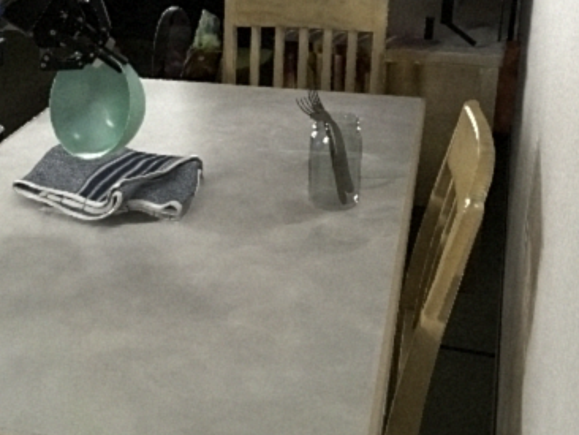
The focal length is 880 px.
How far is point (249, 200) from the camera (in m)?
1.385
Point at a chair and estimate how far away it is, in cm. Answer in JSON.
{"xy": [432, 299], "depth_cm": 108.5}
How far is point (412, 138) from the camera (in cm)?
162.6
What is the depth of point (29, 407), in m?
0.915
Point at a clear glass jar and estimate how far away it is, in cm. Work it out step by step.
Location: (333, 158)
Opposite edges: (335, 111), (335, 211)
Size in pixels = 211 - 111 = 100 px
Physical size ≈ 15.4 cm
Distance = focal length × physical size / size in pixels = 880 × 15.4 / 100 = 135.5 cm
